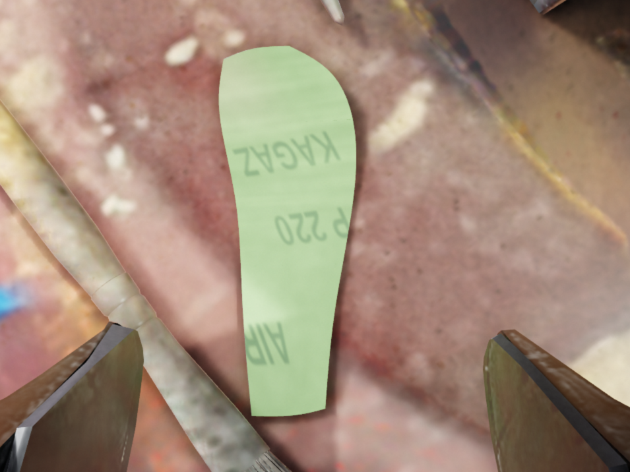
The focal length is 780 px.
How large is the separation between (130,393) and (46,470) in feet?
0.145

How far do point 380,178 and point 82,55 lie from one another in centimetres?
8.4

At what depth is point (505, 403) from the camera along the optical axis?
0.443ft

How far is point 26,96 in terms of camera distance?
0.202 meters

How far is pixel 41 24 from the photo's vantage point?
0.204 meters

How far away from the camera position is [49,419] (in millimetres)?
99

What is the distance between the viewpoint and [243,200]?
0.649 ft

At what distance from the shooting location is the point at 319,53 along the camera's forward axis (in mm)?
204

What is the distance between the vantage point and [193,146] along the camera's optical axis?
20.1 cm

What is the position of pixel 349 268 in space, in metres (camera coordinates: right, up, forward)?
(0.009, -0.008, 0.198)

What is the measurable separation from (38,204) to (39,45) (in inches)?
1.82

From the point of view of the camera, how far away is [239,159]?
0.199 m

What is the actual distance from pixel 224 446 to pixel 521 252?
0.088 meters

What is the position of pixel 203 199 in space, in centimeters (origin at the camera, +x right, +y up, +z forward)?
(-2.9, 0.9, 20.0)

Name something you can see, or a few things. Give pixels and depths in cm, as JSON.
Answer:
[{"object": "brush", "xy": [41, 193], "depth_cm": 18.6}]
